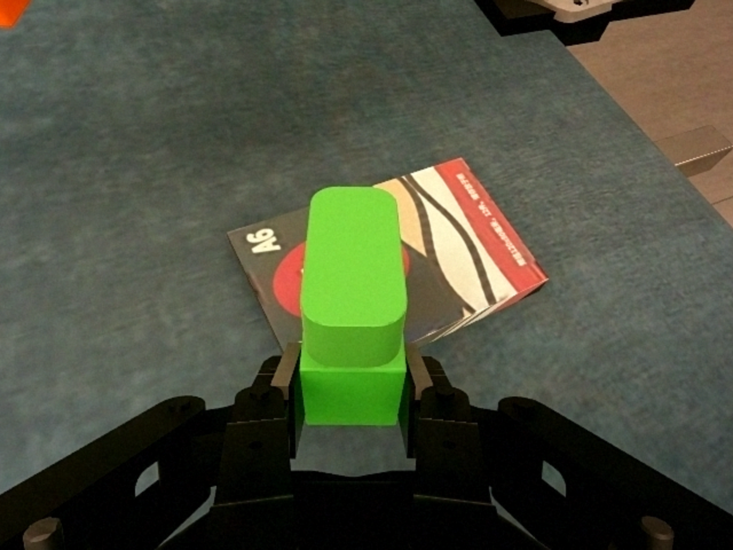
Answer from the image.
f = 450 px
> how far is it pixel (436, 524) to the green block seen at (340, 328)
6.0 centimetres
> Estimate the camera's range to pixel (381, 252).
13.3 centimetres
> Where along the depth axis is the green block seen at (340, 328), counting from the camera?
11.5 centimetres
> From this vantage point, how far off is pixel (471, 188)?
27.9 centimetres
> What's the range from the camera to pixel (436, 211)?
26.8 centimetres
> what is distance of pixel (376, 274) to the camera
12.7 centimetres
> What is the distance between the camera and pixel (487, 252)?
25.6 centimetres
